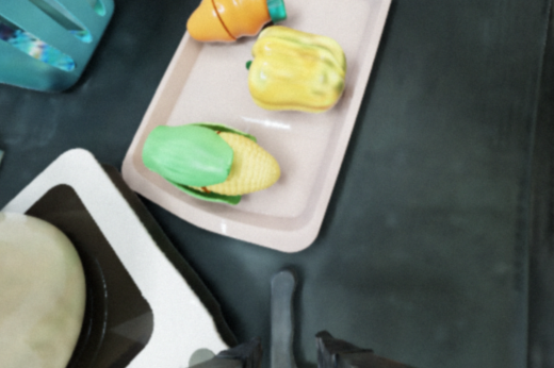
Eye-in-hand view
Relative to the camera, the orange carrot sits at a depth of 14.9 cm.
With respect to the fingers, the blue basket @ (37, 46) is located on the left.
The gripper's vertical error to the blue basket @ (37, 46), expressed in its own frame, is 20.7 cm up.
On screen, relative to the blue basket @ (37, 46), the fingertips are lower.
